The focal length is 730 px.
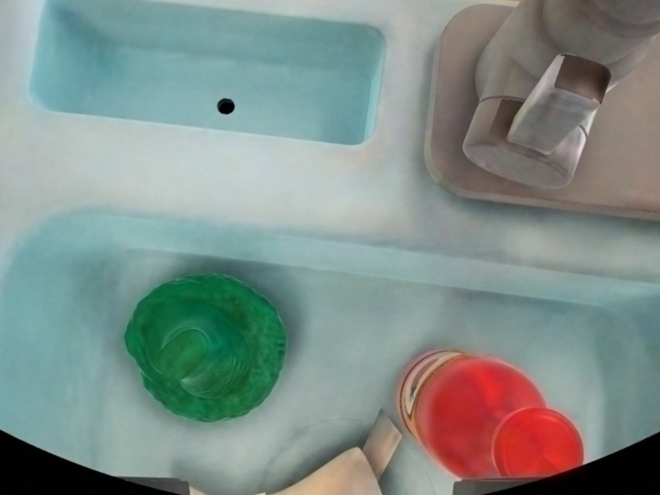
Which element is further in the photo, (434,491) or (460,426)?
(434,491)

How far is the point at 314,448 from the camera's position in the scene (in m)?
0.25

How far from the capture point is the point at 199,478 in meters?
0.24

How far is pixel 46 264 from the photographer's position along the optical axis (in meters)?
0.21

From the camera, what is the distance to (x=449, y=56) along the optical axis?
189 millimetres

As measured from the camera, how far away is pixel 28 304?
209 mm

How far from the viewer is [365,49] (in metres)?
0.21

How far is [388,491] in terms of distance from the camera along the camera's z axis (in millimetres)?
247

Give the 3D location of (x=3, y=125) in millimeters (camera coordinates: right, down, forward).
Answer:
(-87, -33, 195)

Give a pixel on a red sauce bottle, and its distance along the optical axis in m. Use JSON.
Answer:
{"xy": [476, 425], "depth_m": 0.164}

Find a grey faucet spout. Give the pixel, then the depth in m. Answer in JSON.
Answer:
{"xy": [549, 86], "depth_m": 0.119}

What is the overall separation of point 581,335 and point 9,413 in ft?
0.60

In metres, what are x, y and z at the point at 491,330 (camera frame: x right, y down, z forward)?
(0.056, 0.028, 0.250)

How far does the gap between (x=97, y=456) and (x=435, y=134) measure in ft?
0.51

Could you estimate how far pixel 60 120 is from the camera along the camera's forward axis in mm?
195

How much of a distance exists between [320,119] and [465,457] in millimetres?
116

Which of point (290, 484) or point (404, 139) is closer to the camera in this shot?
point (404, 139)

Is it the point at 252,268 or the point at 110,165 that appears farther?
the point at 252,268

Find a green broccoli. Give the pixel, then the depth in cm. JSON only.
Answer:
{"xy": [196, 336], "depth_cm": 19.9}
